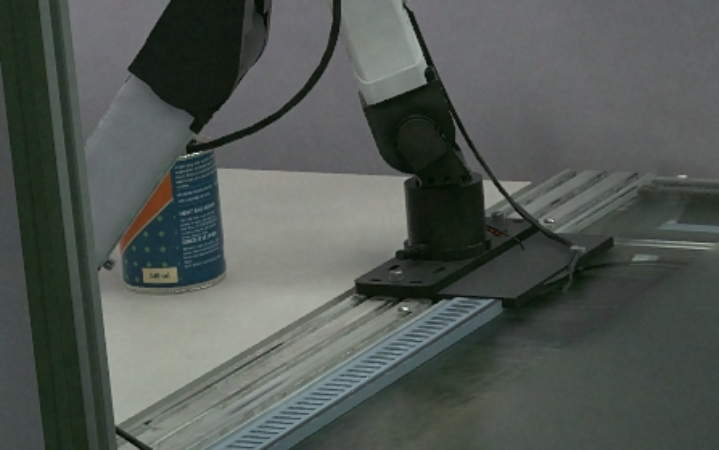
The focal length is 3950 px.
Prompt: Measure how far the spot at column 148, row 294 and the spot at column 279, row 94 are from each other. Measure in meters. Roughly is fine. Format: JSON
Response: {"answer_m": 0.4}

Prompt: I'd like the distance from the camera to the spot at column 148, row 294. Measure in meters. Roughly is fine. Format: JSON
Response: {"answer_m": 3.2}

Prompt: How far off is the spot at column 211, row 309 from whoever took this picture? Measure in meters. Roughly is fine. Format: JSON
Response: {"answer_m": 3.1}

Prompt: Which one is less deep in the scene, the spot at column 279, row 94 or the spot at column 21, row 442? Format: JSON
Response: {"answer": "spot at column 21, row 442"}

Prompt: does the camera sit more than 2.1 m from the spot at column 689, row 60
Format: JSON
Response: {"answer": true}

